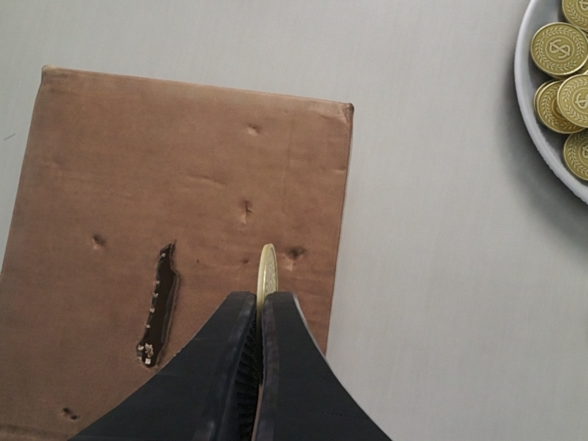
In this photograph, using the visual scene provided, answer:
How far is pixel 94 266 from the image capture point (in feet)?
0.596

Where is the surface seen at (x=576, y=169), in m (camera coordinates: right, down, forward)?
(0.171, -0.031, 0.275)

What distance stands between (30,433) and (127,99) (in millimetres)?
137

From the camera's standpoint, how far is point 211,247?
0.180 meters

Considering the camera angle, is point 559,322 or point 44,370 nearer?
point 44,370

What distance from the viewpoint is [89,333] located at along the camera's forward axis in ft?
0.586

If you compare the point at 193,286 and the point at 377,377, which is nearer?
the point at 193,286

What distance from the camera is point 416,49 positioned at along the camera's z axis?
0.968 ft

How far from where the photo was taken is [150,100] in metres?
0.189

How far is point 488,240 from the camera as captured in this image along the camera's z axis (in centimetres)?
27.9

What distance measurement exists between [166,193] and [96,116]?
1.77 inches

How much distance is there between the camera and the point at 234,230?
0.592 feet

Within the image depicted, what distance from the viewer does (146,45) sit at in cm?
30.4

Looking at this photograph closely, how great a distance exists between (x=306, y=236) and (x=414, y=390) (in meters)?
0.148

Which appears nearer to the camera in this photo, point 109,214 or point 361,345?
point 109,214

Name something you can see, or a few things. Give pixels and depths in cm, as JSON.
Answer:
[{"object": "gold coin", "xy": [568, 45], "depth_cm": 28.0}]

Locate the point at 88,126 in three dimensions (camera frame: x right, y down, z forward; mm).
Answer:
(-85, -39, 189)

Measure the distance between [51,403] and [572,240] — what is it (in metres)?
0.288
